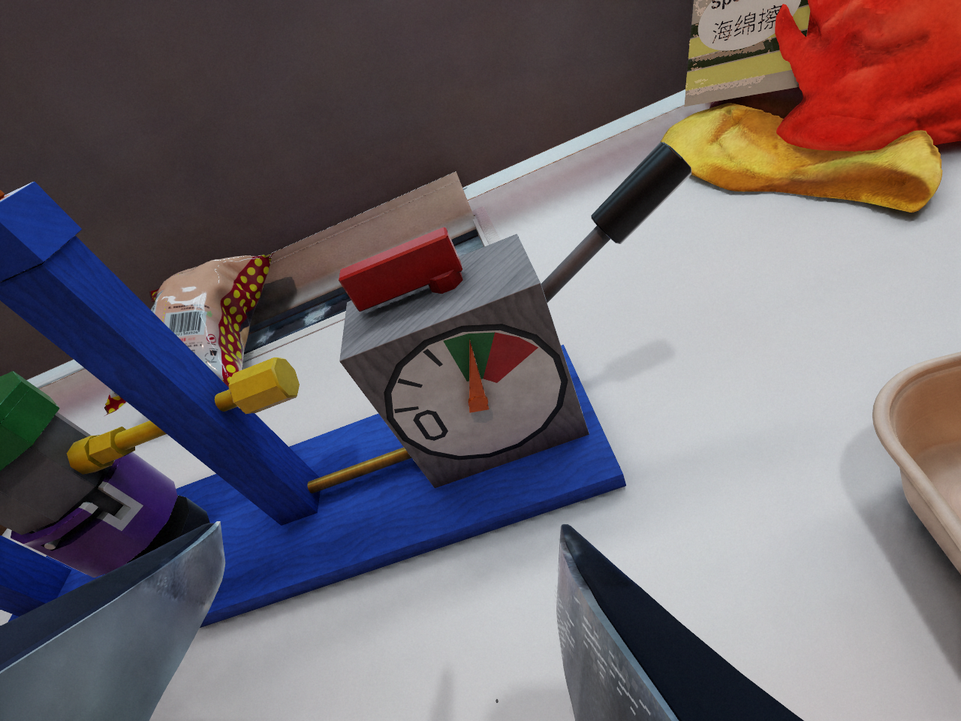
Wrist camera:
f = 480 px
| gripper advance to level with the purple cylinder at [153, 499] | 17.6 cm |
| offset from gripper axis to the surface at [587, 245] | 6.6 cm right, 5.3 cm up |
| fingertip-to-purple cylinder lateral offset | 17.9 cm left |
| the surface at [697, 447] or the surface at [341, 396] nearest fingertips | the surface at [697, 447] |
| depth reading for the surface at [587, 245] | 22.2 cm |
